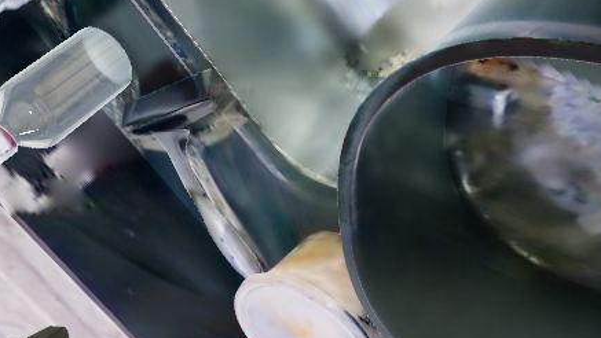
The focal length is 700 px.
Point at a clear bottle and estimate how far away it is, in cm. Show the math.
Location: (91, 69)
Endpoints: (7, 131), (118, 43)
Size in pixels = √((118 − 7)² + (131 − 43)²) = 142 px
Real size ≈ 10.6 cm
Distance from the camera = focal length × real size ÷ size in pixels = 700 × 10.6 ÷ 142 = 52.3 cm
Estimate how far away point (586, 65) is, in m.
0.326
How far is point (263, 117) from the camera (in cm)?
53.9
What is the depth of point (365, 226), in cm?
34.5
